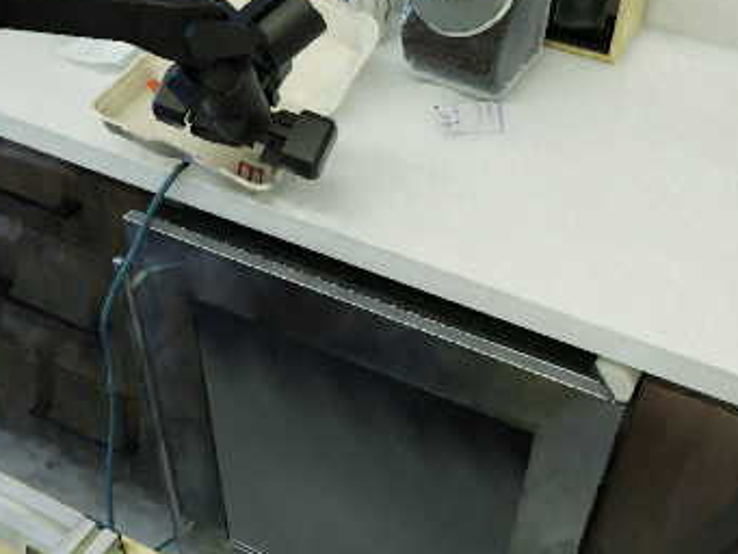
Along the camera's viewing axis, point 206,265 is 1.119 metres out.
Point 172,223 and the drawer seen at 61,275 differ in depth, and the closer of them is point 172,223.
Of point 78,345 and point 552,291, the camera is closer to point 552,291.
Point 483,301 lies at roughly 1.006 metres from the camera.
